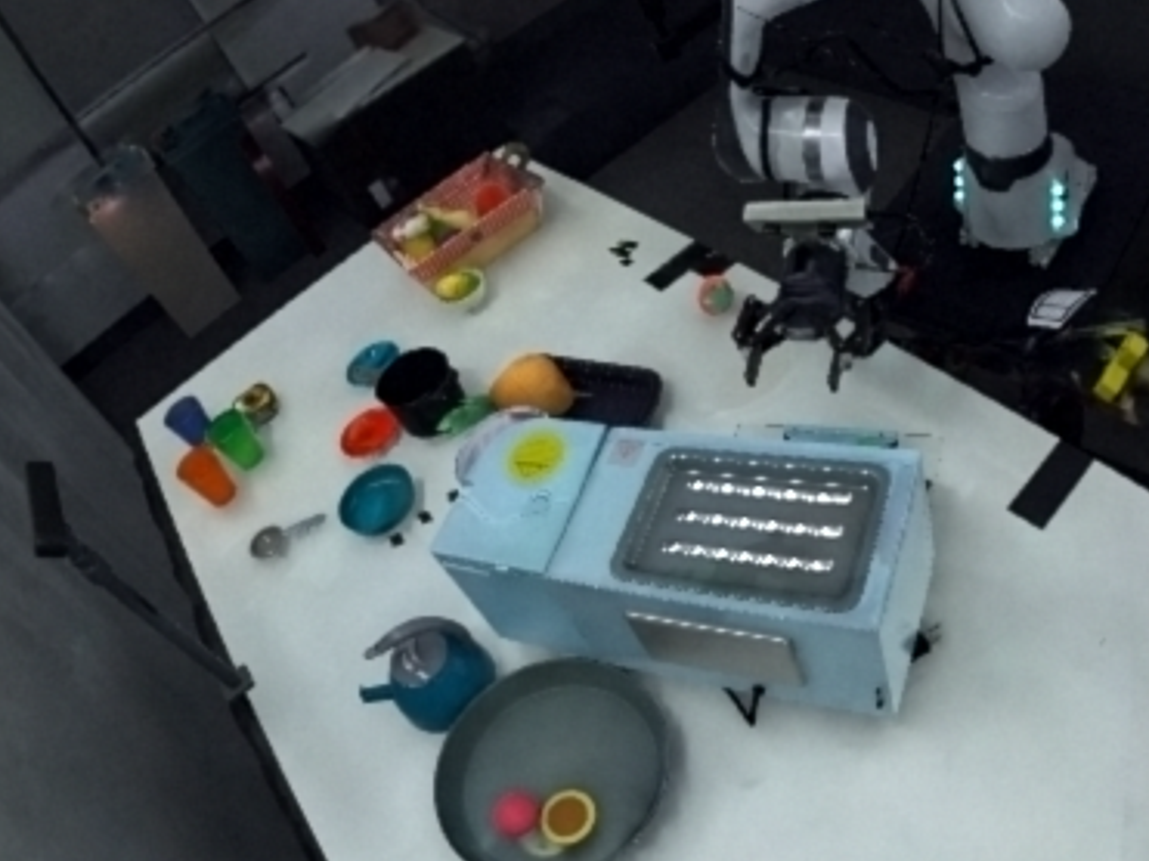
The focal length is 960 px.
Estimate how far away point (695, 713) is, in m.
0.911
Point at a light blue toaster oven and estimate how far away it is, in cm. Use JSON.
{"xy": [518, 512], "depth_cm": 92.4}
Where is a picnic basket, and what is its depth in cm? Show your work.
Pixel: (463, 193)
Edges: (402, 267), (538, 173)
Apparent span = √((538 − 402)² + (267 − 173)²) = 165 px
Actual span ≈ 28.3 cm
Distance from the camera = focal length × actual span ÷ apparent span = 960 × 28.3 ÷ 165 = 164.7 cm
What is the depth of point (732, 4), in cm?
93.1
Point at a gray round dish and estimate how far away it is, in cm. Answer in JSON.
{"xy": [583, 744], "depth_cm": 93.3}
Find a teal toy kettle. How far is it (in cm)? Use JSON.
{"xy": [438, 716], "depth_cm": 99.0}
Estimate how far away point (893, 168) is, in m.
2.568
